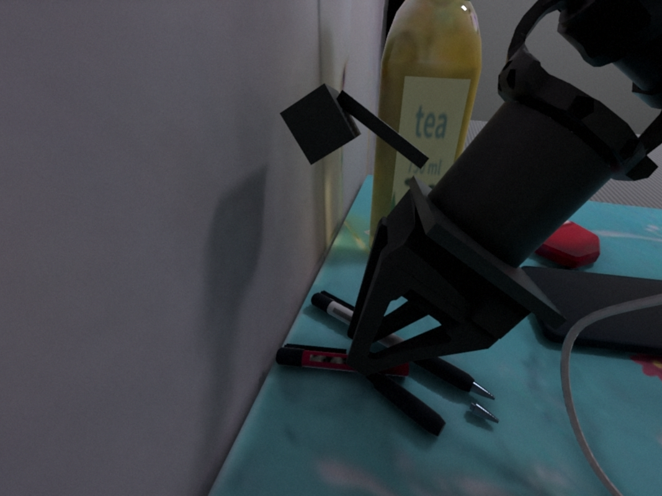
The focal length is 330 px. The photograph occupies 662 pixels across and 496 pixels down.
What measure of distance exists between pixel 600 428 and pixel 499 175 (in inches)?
6.42

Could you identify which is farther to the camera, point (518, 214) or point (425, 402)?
point (425, 402)

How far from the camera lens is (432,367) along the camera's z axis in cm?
20.2

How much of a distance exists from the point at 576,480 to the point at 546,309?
10.8cm

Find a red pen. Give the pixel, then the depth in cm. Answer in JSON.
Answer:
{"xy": [335, 356], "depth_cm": 20.9}

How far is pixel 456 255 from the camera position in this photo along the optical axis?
0.118 metres

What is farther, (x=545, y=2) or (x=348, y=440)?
(x=348, y=440)

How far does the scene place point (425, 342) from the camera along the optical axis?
168 mm

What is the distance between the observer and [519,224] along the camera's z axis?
0.132m

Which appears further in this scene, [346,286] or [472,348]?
[346,286]

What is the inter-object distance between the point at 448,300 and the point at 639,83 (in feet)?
0.408

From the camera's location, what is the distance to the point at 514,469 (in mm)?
162

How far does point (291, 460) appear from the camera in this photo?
0.171 m

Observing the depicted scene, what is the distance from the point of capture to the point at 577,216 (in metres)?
0.379

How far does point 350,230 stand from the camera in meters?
0.354

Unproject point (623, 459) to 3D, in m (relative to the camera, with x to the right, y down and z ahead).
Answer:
(0.155, 0.112, 0.163)

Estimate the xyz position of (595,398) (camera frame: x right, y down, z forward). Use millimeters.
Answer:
(163, 93, 191)

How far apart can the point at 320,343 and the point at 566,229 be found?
0.927 ft
